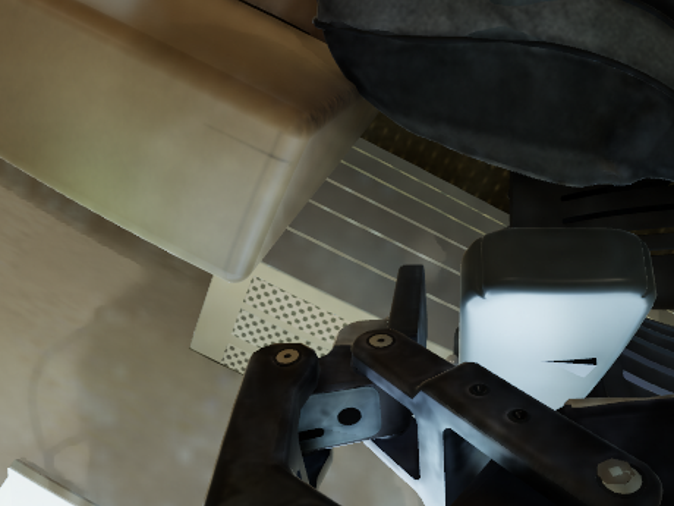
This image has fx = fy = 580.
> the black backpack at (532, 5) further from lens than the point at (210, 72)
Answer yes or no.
Yes.
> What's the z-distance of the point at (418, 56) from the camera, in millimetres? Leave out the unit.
394
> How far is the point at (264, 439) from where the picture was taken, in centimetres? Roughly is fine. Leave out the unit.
9
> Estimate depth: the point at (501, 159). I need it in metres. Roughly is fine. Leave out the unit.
0.41
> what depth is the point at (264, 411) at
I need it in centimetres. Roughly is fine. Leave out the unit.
10
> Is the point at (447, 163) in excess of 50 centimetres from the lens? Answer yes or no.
Yes.
